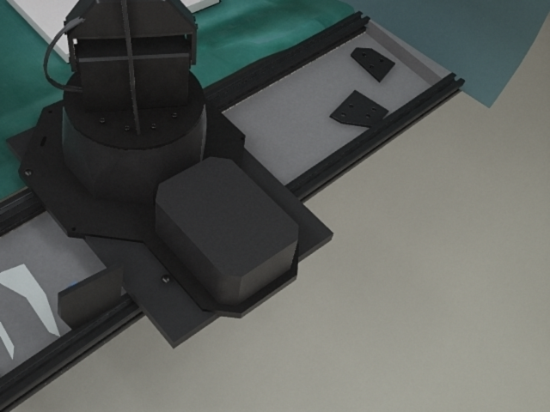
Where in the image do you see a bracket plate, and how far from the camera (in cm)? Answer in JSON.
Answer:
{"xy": [357, 103], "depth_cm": 79.2}

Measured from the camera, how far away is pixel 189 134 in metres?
0.59

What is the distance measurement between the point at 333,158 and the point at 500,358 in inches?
36.63

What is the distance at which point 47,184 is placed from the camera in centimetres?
62.6

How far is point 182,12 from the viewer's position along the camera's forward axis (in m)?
0.54

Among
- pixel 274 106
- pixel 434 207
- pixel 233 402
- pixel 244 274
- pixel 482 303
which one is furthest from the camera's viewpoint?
pixel 434 207

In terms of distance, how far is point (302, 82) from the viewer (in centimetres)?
80.8

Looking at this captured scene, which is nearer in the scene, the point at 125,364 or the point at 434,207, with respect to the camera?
the point at 125,364

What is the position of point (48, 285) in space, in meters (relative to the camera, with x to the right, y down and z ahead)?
(-0.199, 0.070, 0.601)

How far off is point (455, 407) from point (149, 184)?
1.00 m

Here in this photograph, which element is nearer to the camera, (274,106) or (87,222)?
(87,222)

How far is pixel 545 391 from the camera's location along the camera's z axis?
55.89 inches

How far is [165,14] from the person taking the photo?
0.53 meters

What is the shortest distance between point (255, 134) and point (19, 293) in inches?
11.66

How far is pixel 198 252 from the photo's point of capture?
21.80 inches

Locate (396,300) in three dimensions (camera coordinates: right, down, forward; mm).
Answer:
(268, 209, 1507)

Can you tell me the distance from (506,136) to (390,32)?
1.14 m

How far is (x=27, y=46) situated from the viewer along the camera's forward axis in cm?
77.1
